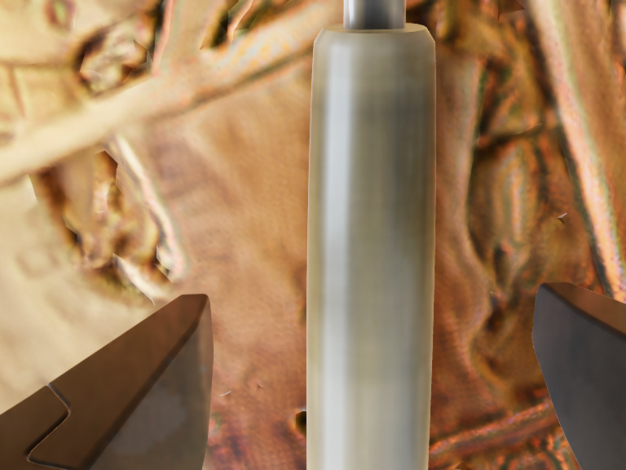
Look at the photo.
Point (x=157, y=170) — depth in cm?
12.0
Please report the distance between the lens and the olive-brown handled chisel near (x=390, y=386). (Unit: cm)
11.6
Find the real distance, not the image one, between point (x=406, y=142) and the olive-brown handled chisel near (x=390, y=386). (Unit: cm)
3.8
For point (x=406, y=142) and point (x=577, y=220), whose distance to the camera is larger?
point (x=577, y=220)
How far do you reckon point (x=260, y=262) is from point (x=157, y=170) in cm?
2.3
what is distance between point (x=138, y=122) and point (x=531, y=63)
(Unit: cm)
6.3
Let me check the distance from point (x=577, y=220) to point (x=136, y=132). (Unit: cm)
7.6
